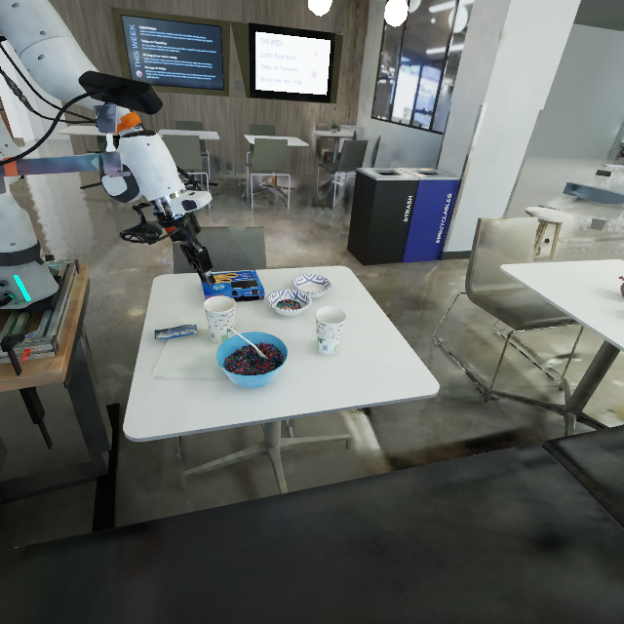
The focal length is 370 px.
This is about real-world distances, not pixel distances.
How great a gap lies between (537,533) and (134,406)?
1.011m

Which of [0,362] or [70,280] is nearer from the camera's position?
[0,362]

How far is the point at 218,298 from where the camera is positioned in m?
1.045

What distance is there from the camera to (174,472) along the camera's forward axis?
1.521 meters

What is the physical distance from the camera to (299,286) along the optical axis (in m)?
1.362

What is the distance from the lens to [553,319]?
1.874 m

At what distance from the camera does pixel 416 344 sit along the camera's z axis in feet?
7.944

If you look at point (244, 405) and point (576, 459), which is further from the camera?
point (576, 459)

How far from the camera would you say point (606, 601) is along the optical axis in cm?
78.8

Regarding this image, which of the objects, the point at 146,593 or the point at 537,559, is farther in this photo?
the point at 537,559

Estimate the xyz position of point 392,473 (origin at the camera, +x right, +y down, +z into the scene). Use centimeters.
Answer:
(22.5, 45.2, 103.4)

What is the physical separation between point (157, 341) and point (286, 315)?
1.279ft

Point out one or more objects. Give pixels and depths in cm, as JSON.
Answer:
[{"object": "paper cup", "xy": [325, 319], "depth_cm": 105.4}, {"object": "blue bowl", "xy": [260, 381], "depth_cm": 88.1}, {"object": "chair", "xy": [488, 241], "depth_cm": 210.4}, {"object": "empty patterned paper bowl", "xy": [317, 288], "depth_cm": 136.6}]

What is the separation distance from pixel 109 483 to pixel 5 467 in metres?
0.480

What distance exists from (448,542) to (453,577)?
7.4 centimetres

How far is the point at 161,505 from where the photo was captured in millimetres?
1400

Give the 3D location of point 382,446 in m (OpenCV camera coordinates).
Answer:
(0.327, 0.620, 1.707)

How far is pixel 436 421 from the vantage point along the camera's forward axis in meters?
1.858
